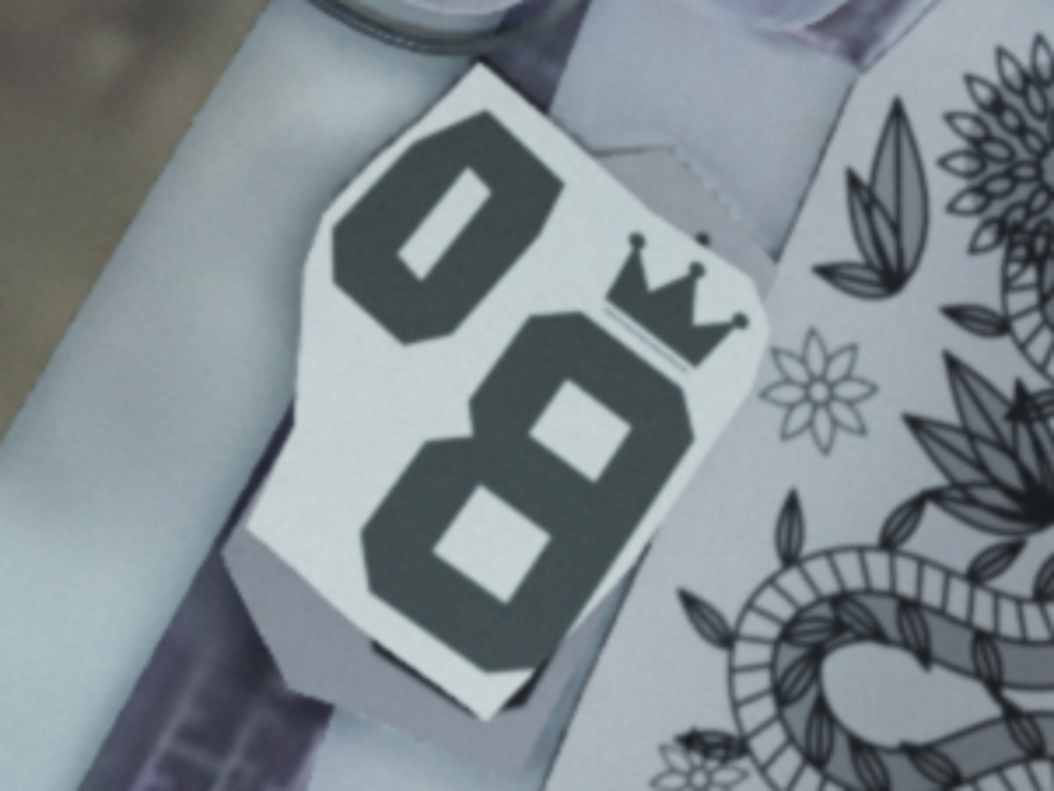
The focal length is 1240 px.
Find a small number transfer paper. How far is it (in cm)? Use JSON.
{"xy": [453, 505], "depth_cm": 24.2}
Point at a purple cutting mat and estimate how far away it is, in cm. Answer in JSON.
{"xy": [208, 768], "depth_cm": 23.1}
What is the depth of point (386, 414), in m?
0.241
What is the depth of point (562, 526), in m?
0.247
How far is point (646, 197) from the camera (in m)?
0.261
